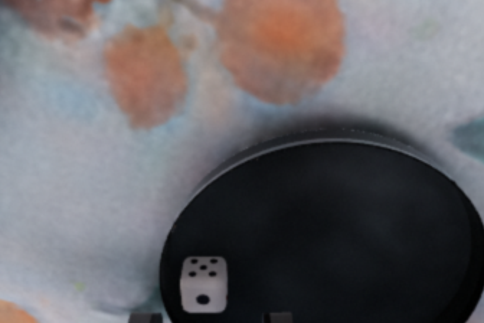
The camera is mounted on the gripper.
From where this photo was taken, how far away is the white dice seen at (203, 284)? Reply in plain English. The depth of the white dice seen at (203, 284) is 140 mm.
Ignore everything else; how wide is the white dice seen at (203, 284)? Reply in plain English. A gripper closing on the white dice seen at (203, 284) needs an opening of about 12 mm.
